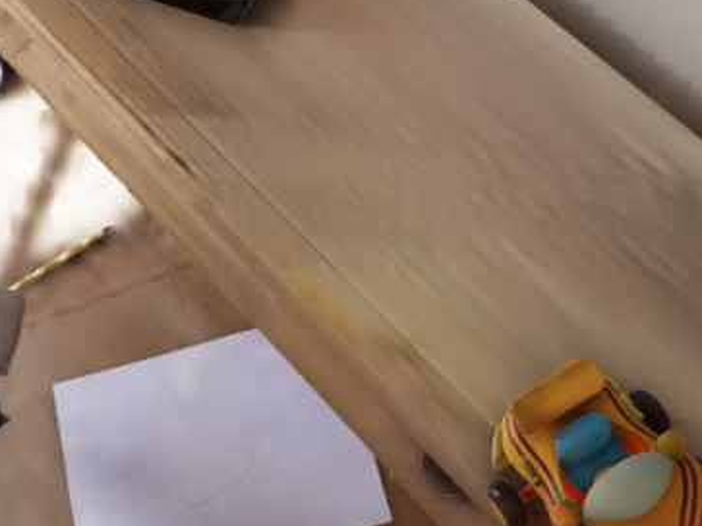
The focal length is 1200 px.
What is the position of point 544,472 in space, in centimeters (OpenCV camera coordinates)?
(9.2, 10.0, 56.8)

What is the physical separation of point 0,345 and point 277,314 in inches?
9.83

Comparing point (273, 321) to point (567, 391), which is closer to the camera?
point (567, 391)

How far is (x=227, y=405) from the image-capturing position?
1.107m

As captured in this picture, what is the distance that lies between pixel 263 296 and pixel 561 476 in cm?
24.3

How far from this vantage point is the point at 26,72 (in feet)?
2.805

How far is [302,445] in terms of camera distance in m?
1.081

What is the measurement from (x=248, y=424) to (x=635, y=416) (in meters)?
0.574

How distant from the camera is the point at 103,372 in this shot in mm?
1136

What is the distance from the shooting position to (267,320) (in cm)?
74.0

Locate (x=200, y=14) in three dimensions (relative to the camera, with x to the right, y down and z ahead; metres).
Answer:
(-0.097, -0.159, 0.777)

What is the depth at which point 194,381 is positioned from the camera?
1121 millimetres

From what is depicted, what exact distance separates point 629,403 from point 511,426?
0.058 meters

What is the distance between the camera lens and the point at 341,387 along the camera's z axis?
2.333ft

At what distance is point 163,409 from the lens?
1111 mm
